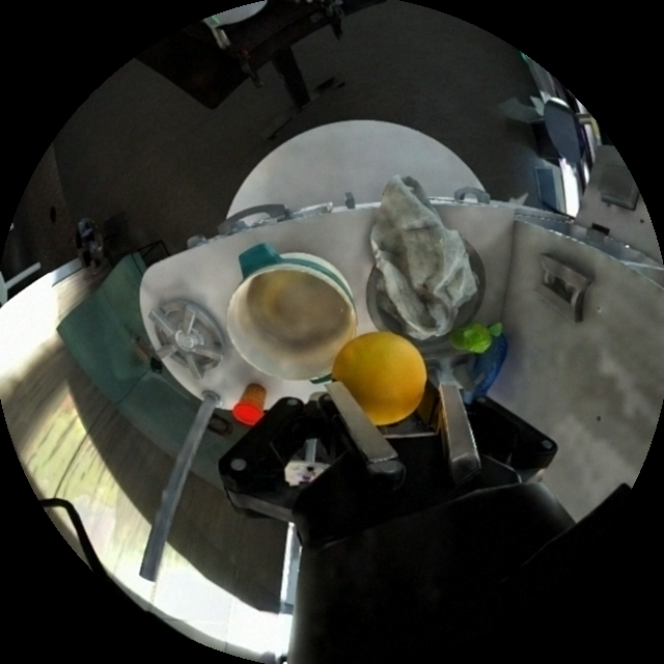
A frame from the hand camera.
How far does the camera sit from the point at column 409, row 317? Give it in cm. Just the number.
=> 25.8
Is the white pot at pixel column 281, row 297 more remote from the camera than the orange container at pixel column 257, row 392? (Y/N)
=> N.
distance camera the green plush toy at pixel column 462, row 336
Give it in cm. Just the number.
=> 26.4
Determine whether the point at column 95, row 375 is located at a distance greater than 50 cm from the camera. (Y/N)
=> Y.
